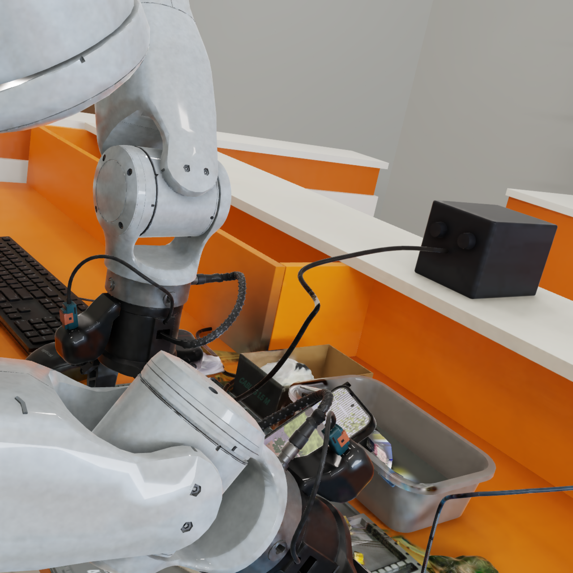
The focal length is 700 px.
Q1. Find the distance between the black box at pixel x=489, y=259 and the camera. (Unit: inches)
A1. 36.2 inches

Q2. How far would I have to move to get from the black box at pixel x=489, y=259 to the spot at pixel x=163, y=536 in a straight line (inches)?
A2. 27.2 inches

Q3. Measure how far the spot at pixel x=190, y=201 and the spot at pixel x=194, y=66 are from each other. (Unit: inches)
A3. 4.7 inches

Q4. What distance separates the spot at pixel x=75, y=20 from the spot at pixel x=188, y=148 (inches)?
A4. 10.4 inches

Q5. How far is the spot at pixel x=163, y=18 to the spot at pixel x=460, y=570 (inches)?
A5. 21.8 inches

Q6. For the spot at pixel x=194, y=66 and the spot at pixel x=75, y=20, which is farther from the camera?
A6. the spot at pixel x=194, y=66

